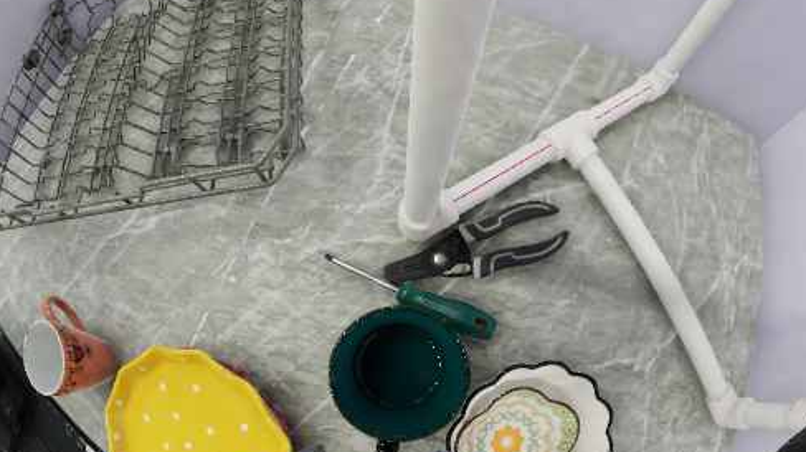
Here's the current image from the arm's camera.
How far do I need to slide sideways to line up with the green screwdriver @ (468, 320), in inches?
Right: 2.5 in

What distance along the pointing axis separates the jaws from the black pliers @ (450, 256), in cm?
22.4 cm

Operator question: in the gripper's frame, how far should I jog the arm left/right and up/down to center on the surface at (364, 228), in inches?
Left: 0.9 in / down: 0.8 in

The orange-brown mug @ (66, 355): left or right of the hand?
Left

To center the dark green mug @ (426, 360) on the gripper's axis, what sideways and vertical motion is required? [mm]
Right: 33 mm / down: 110 mm

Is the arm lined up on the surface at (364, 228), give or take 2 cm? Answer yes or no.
No

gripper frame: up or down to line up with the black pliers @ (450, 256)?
Down

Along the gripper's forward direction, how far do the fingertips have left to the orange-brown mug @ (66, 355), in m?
0.093 m

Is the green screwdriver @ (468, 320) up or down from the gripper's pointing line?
Down

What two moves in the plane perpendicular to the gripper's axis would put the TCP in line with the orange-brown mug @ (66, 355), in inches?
Left: 10.6 in / down: 3.5 in

